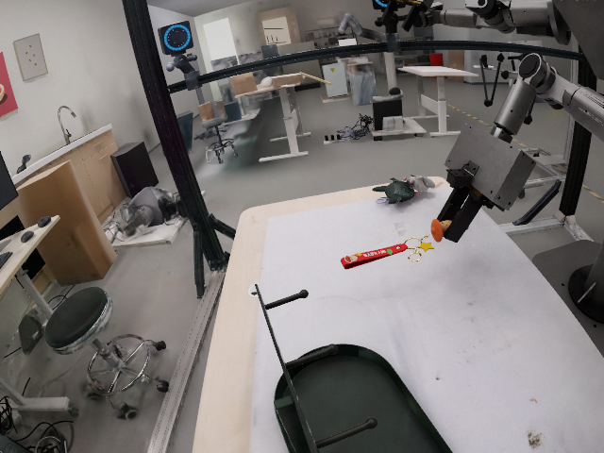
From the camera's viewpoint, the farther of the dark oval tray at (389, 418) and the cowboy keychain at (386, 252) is the cowboy keychain.
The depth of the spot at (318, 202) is 0.828 m.
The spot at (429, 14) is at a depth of 0.817 m.
